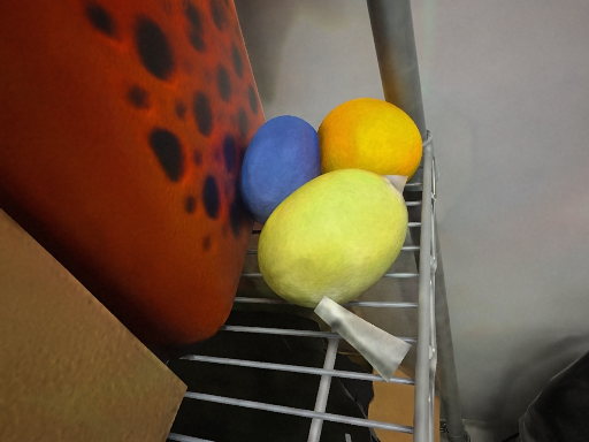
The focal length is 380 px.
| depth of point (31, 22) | 10.1 cm. |
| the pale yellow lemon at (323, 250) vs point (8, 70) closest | Point (8, 70). |
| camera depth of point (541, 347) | 53.9 cm. |
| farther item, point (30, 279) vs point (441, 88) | Point (441, 88). |
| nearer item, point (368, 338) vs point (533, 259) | Point (368, 338). |
